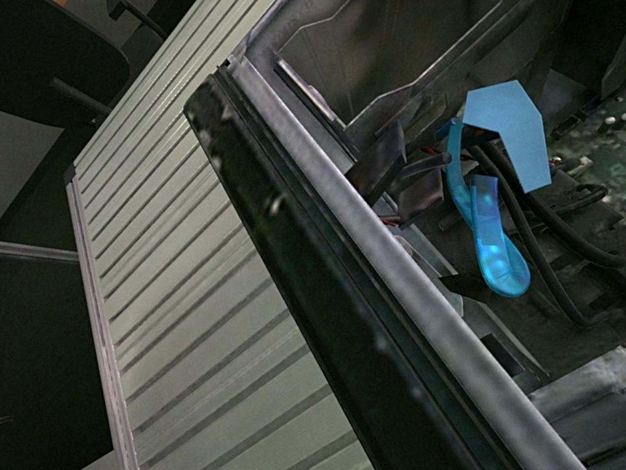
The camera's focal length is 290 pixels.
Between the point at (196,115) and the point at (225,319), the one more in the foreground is the point at (196,115).
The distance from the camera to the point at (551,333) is 5 in.
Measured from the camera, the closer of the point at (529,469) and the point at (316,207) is the point at (529,469).
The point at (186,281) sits 15 in from the camera.
